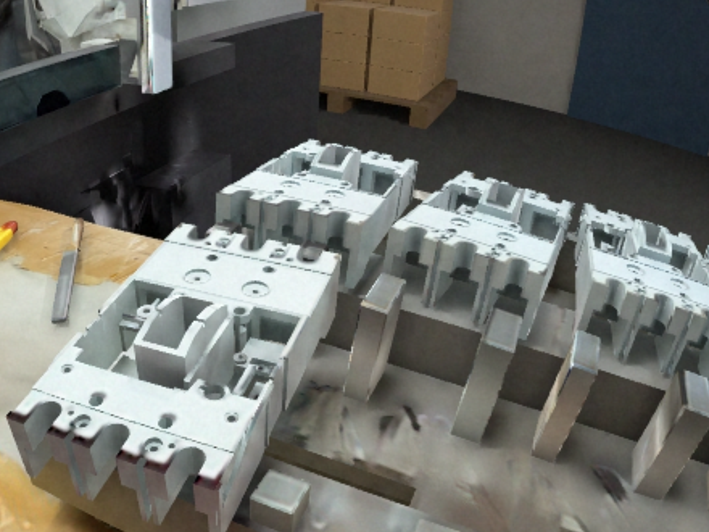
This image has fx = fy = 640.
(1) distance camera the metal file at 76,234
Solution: around 45.9 cm
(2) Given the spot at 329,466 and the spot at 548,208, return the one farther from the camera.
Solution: the spot at 548,208
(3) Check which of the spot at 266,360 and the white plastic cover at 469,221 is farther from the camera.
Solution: the white plastic cover at 469,221
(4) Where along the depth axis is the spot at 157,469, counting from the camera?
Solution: around 16.5 cm
